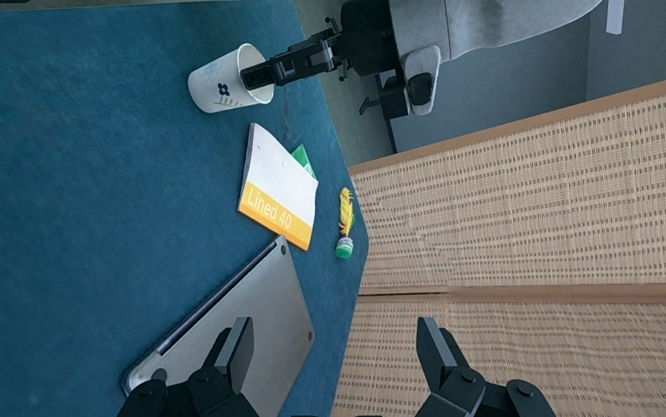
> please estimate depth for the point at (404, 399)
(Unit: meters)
roughly 0.874 metres
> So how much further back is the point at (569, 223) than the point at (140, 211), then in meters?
roughly 0.652 metres
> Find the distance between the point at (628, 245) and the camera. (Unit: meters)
roughly 0.926 metres
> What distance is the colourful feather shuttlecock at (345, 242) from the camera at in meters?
roughly 0.770 metres
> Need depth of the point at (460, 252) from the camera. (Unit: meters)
roughly 1.088 metres
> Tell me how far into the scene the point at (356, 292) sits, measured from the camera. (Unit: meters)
roughly 0.872 metres
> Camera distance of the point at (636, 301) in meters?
roughly 0.920 metres
